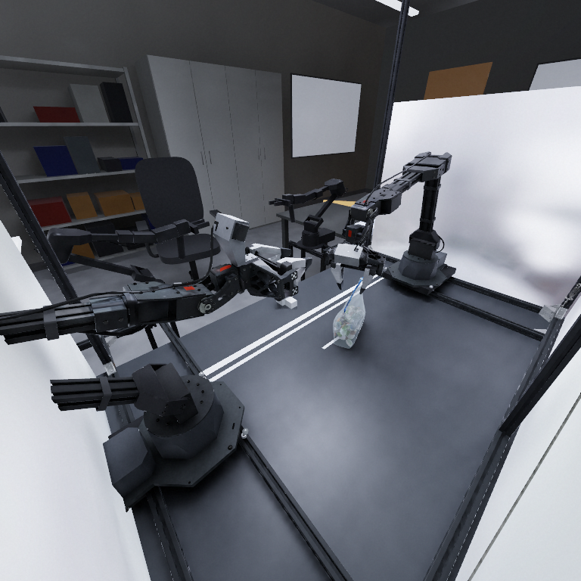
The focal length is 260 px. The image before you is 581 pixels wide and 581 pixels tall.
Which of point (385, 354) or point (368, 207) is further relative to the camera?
point (385, 354)

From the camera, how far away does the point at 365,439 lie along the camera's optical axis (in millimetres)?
530

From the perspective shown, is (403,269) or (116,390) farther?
(403,269)

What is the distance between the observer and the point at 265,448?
518 millimetres

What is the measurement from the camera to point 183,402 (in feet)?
1.363

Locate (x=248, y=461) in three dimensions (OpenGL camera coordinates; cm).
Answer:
(-8.1, -33.1, -49.8)

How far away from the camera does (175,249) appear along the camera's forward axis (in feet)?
6.838

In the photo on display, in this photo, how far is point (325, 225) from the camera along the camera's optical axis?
1.795 meters

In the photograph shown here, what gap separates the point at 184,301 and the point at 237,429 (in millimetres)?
289

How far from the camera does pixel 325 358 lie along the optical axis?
2.366 feet

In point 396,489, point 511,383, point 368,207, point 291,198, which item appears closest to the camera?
point 396,489

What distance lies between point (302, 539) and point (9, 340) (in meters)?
0.476

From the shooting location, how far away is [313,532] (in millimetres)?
394

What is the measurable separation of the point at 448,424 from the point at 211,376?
0.562 meters

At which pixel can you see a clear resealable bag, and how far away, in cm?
(351, 323), 70.0 cm

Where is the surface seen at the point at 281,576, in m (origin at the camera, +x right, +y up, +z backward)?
(-0.012, -0.410, -0.369)

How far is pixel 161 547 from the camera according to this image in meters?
0.397

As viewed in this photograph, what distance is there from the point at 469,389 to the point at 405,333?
0.217 meters
